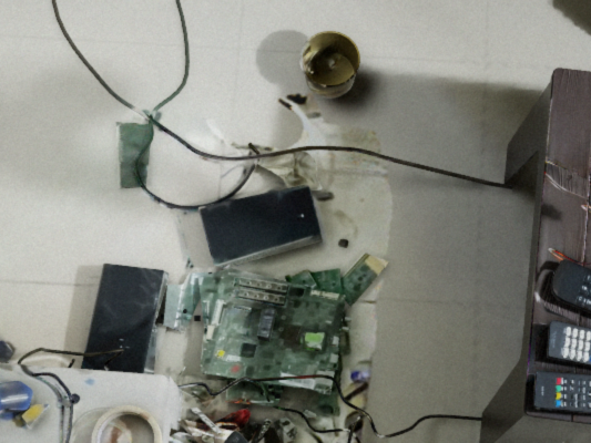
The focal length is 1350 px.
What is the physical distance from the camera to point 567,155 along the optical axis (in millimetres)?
1690

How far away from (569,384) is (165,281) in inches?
26.36

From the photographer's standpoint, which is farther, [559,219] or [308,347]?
[308,347]

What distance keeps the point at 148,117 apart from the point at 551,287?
743 millimetres

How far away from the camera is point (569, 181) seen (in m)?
1.680

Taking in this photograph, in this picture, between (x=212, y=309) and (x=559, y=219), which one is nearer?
(x=559, y=219)

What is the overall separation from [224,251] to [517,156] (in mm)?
448

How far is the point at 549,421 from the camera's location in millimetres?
1636

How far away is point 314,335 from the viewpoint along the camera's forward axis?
1948 mm

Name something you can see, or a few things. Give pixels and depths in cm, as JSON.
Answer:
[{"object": "brass coloured tin", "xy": [334, 67], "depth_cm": 210.0}, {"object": "green circuit board", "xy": [265, 320], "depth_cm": 194.7}]

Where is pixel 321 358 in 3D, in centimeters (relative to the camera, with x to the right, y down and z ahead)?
(3.7, 19.7, 194.3)

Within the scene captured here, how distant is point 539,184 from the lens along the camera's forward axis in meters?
1.738

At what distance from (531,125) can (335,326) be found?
1.322 ft

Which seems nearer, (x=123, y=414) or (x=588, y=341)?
(x=588, y=341)

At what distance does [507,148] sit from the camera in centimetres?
205.8

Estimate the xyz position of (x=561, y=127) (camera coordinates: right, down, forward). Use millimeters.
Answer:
(336, -118, 1701)

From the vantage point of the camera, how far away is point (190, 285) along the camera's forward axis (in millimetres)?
2004

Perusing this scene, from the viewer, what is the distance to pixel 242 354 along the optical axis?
195.0 centimetres
